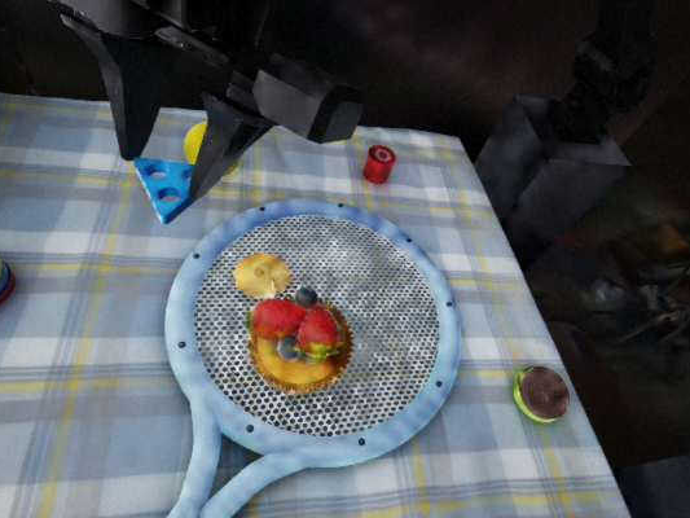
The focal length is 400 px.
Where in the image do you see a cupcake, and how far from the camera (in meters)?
[299, 341], 0.240 meters

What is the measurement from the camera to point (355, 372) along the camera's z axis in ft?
0.98

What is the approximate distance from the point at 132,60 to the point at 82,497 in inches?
9.84

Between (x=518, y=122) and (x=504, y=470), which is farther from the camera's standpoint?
(x=518, y=122)

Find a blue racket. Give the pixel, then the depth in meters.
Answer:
[212, 418], 0.259 meters

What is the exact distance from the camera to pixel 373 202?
412 mm

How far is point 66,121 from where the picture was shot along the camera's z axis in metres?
0.40

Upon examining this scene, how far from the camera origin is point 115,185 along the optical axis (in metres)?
0.37

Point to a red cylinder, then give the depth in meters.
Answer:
(374, 161), 0.408 meters

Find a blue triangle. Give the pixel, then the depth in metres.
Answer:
(167, 187), 0.258 metres

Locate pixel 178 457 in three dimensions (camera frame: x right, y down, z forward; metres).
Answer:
(-0.103, 0.124, 0.259)

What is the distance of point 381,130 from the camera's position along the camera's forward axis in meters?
0.49

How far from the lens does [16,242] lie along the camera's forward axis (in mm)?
320

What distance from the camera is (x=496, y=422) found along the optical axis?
30.8 centimetres

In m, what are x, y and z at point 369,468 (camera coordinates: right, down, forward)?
(0.017, 0.142, 0.274)

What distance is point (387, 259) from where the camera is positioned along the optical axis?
377mm

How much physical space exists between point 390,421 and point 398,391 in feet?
0.08

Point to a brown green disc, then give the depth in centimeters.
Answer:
(537,386), 31.7 centimeters

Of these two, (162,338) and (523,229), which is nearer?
(162,338)

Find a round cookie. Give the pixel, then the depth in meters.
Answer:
[262,267], 0.327 meters

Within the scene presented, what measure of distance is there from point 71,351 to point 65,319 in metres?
0.03

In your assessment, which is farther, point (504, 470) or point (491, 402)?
point (491, 402)

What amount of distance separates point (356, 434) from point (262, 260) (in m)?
0.15
